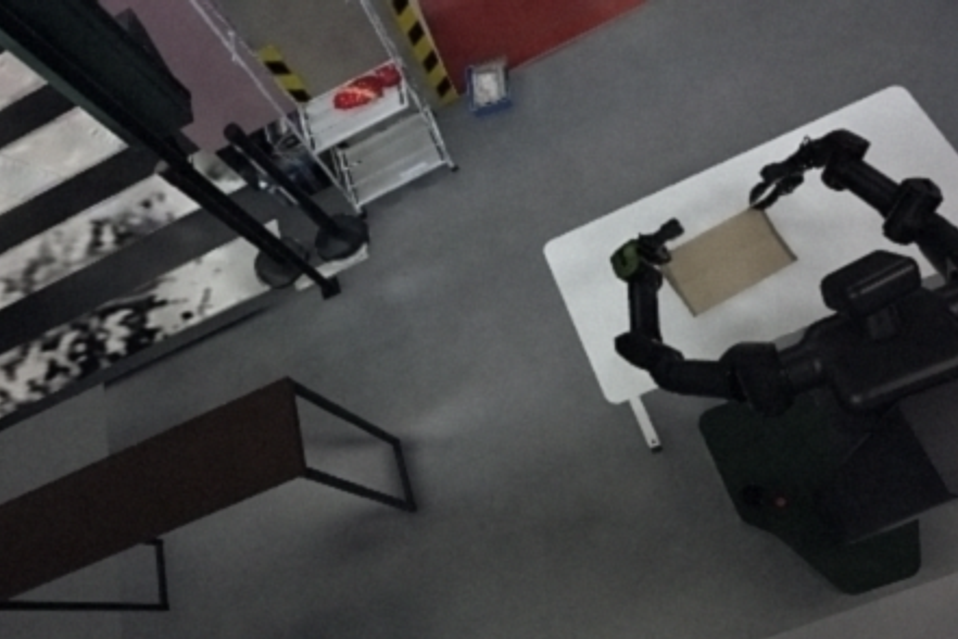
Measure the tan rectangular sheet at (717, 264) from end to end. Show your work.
Physical size ≈ 34.5 cm
Edges: (673, 289), (777, 231)
Size in the image = sqrt((777 - 673)^2 + (289 - 231)^2) = 119 px
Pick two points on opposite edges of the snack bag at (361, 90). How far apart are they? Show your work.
Physical size ≈ 23.8 cm
Edges: (332, 100), (380, 84)
Size in the image = sqrt((380 - 332)^2 + (100 - 84)^2) = 51 px
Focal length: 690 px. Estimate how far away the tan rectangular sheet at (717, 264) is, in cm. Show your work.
Distance = focal length * physical size / size in the image = 690 * 34.5 / 119 = 200.0 cm
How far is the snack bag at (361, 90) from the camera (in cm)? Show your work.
Distance = focal length * physical size / size in the image = 690 * 23.8 / 51 = 322.0 cm
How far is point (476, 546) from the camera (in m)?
2.807
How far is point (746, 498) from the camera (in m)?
2.234
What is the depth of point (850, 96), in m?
2.997
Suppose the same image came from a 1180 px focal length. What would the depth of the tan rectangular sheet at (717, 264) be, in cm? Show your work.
Distance = focal length * physical size / size in the image = 1180 * 34.5 / 119 = 342.1 cm
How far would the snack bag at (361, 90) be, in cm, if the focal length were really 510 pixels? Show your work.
Distance = focal length * physical size / size in the image = 510 * 23.8 / 51 = 238.0 cm
